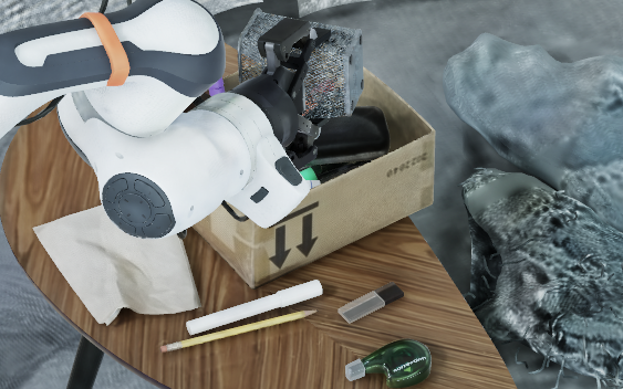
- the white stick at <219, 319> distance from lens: 2.73 metres
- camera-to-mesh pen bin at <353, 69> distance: 2.64 metres
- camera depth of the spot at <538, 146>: 3.49 metres
